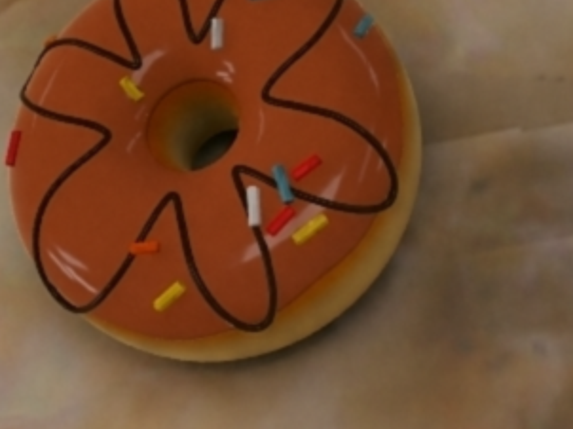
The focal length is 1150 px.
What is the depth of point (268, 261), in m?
0.13
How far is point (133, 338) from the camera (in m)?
0.14
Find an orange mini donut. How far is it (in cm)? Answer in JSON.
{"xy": [219, 35], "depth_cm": 14.7}
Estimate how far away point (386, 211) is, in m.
0.14
